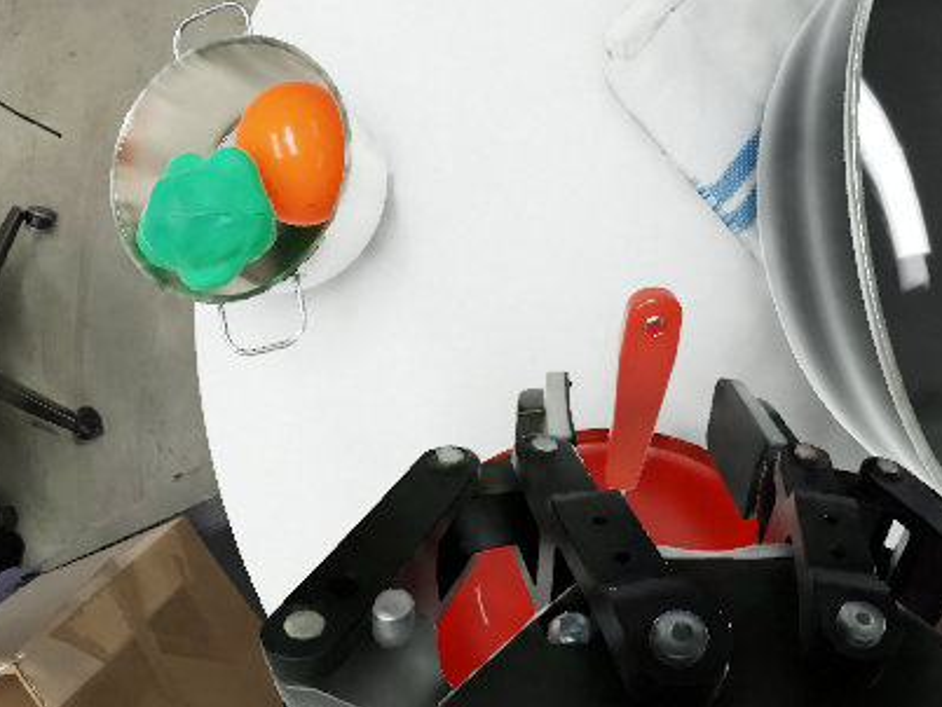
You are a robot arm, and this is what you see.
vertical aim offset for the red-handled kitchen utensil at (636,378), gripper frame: 0.3 centimeters up
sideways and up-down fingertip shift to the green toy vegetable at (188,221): 13.7 centimeters to the left, 4.9 centimeters up
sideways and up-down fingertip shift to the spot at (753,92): 6.4 centimeters to the right, 9.0 centimeters up
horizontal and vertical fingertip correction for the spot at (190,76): 15.5 centimeters to the left, 9.8 centimeters up
